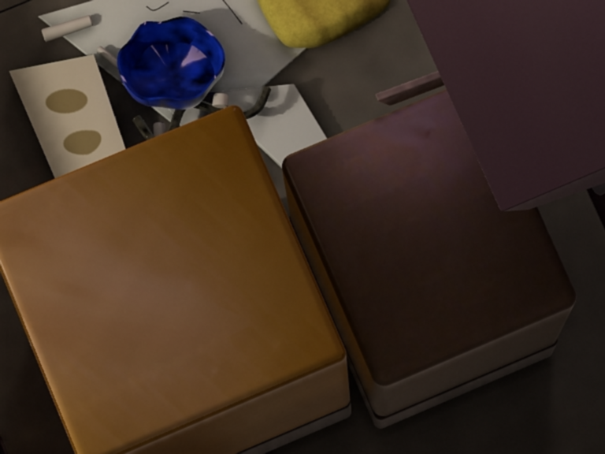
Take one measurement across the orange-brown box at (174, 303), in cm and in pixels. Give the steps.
True span ~ 20.3 cm
Edge pixels: (37, 361), (302, 250)
Span in the image = sqrt((302 - 37)**2 + (361 - 250)**2) = 287 px
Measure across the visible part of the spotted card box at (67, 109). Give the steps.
True span ~ 7.0 cm
Edge pixels: (32, 124), (107, 93)
Span in the image = sqrt((107 - 32)**2 + (124 - 93)**2) = 81 px
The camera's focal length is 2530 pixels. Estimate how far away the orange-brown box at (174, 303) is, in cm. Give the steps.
Depth = focal length * true span / span in the image = 2530 * 20.3 / 287 = 179.0 cm
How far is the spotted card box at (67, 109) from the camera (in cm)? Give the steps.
Depth = focal length * true span / span in the image = 2530 * 7.0 / 81 = 218.6 cm
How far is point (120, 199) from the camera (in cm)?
180.9
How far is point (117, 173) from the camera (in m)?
1.812
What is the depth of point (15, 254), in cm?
180.1
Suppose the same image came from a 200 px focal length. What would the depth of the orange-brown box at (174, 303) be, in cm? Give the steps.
Depth = focal length * true span / span in the image = 200 * 20.3 / 287 = 14.1 cm
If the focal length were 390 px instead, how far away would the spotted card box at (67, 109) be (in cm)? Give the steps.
Depth = focal length * true span / span in the image = 390 * 7.0 / 81 = 33.7 cm
